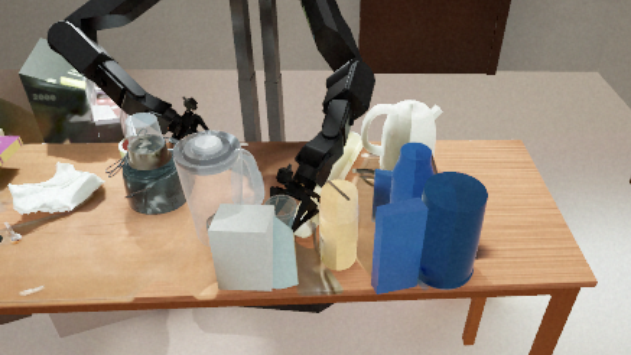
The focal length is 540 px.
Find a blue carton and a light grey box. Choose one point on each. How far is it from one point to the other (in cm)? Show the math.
Blue carton: at (402, 256), depth ≈ 113.3 cm
Light grey box: at (238, 224), depth ≈ 108.9 cm
Offset in the image plane ≈ 33.7 cm
Depth offset = 113.3 − 108.9 = 4.4 cm
Straight-line distance = √(offset in the image plane² + depth offset²) = √(33.7² + 4.4²) = 34.0 cm
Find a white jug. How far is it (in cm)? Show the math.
Location: (400, 130)
Edge pixels: (360, 135), (435, 135)
Size in pixels = 435 − 360 = 75 px
Real size ≈ 19.9 cm
Depth = focal length × real size ÷ size in pixels = 540 × 19.9 ÷ 75 = 143.3 cm
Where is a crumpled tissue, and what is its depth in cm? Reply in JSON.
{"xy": [58, 194], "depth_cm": 134.1}
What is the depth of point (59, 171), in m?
1.395
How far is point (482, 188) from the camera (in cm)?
113.0
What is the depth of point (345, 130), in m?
1.323
